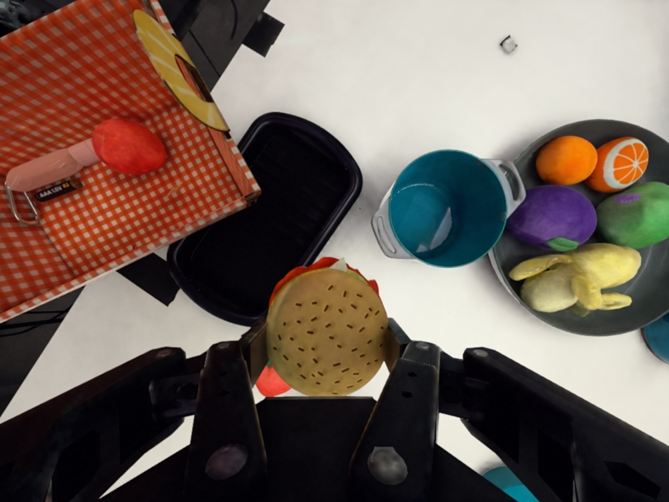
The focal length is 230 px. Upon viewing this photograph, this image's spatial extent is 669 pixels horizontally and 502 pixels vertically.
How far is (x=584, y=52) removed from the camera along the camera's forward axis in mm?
301

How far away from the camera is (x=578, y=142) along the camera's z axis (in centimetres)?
25.3

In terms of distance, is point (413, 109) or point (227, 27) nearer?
point (413, 109)

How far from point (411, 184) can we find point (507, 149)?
0.446 ft

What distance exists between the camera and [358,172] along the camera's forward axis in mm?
271

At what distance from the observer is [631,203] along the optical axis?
0.250 m

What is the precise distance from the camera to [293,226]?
0.299 m

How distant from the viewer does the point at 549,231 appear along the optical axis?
247 millimetres

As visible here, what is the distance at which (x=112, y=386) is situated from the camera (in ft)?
0.204

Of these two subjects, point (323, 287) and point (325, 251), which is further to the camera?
point (325, 251)

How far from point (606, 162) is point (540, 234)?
0.389 feet

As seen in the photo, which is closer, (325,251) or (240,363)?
(240,363)

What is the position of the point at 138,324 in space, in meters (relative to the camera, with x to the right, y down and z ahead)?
(-0.258, 0.097, 0.302)

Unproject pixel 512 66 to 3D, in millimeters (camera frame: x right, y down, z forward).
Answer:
(233, -242, 301)

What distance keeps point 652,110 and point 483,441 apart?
19.60 inches

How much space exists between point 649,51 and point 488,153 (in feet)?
0.818

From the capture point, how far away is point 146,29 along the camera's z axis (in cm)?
14.0
